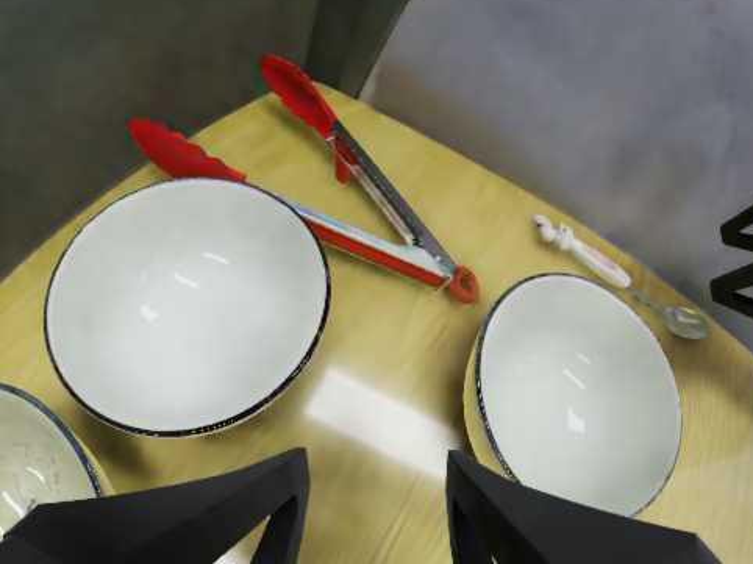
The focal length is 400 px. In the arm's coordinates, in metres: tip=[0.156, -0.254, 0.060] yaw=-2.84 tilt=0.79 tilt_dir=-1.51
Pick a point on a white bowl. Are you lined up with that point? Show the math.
White bowl: pixel (146, 283)
Where the gripper would land if lowered vertically: (341, 491)
Gap right in the picture ≈ -0.117 m
Gap up in the picture ≈ 0.087 m
Picture right, in the arm's axes = (cos(yaw), sin(yaw)) = (cos(-2.84), sin(-2.84)) = (-0.955, -0.297)
Picture up, in the arm's axes = (-sin(yaw), cos(yaw)) = (0.297, -0.955)
Move = gap right * picture right + gap up * picture up = -0.117 * (-0.955, -0.297) + 0.087 * (0.297, -0.955) = (0.138, -0.048) m
Target = tip + move = (0.156, -0.254) + (0.138, -0.048) = (0.294, -0.302) m
Length of the move = sqrt(0.138^2 + (-0.048)^2) = 0.146 m
Lined up (within 0.02 m)? 0.146 >= 0.02, so no
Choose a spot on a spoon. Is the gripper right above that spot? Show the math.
Spoon: pixel (605, 269)
Where the gripper would land if lowered vertically: (341, 491)
Gap right in the picture ≈ 0.196 m
Gap up in the picture ≈ 0.160 m
Picture right, in the arm's axes = (cos(yaw), sin(yaw)) = (cos(-2.84), sin(-2.84)) = (-0.955, -0.297)
Picture up, in the arm's axes = (-sin(yaw), cos(yaw)) = (0.297, -0.955)
Move = gap right * picture right + gap up * picture up = 0.196 * (-0.955, -0.297) + 0.160 * (0.297, -0.955) = (-0.140, -0.211) m
Target = tip + move = (0.156, -0.254) + (-0.140, -0.211) = (0.016, -0.465) m
Length of the move = sqrt((-0.140)^2 + (-0.211)^2) = 0.253 m
Lined up (within 0.02 m)? 0.253 >= 0.02, so no
